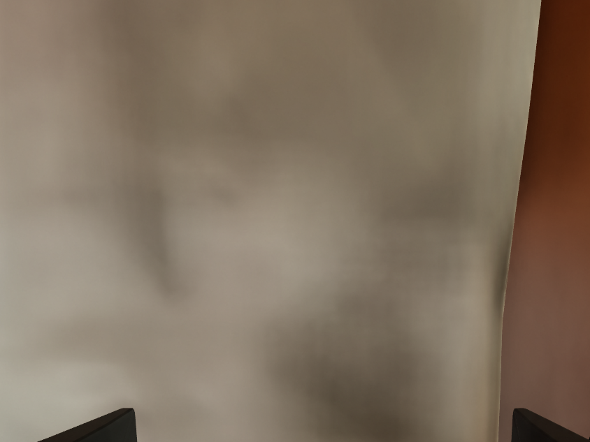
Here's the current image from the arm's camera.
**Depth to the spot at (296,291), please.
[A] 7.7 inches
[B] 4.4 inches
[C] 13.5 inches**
[A]

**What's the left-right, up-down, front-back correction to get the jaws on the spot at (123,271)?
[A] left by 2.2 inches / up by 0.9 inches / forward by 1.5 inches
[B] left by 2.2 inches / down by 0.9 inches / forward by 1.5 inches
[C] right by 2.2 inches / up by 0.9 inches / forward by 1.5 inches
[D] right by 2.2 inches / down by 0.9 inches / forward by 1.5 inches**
[A]

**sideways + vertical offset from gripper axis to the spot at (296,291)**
Left by 0.3 inches / up by 0.8 inches.

